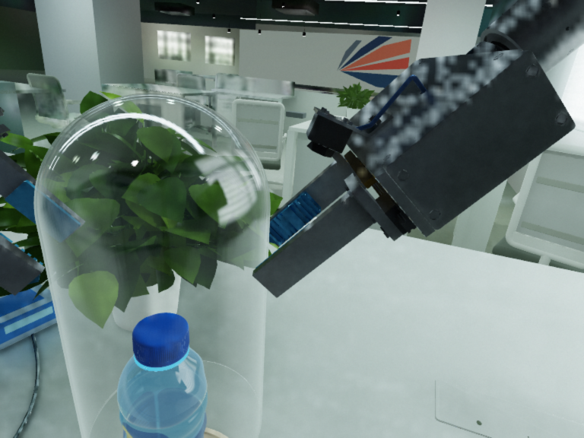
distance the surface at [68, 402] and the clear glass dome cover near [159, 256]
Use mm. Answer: 420 mm.
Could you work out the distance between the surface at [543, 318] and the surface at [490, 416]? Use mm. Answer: 339 mm.
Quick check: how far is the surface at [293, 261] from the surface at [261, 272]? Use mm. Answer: 21 mm.
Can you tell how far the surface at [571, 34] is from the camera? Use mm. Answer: 200 mm.
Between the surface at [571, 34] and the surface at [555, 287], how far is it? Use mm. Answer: 857 mm.
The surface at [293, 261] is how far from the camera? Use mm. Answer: 226 mm.
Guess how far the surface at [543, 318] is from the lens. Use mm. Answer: 748 mm.
